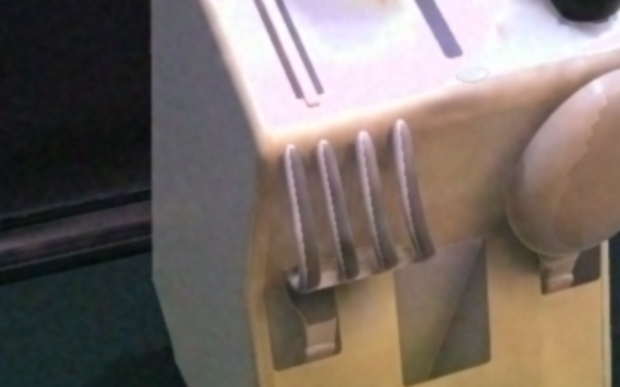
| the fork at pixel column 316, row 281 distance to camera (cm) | 16.4 |
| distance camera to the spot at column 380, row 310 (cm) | 19.8 |
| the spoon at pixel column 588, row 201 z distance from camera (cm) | 17.3 |
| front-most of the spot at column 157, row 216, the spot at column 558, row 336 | spot at column 558, row 336 |
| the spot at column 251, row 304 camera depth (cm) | 19.0 |
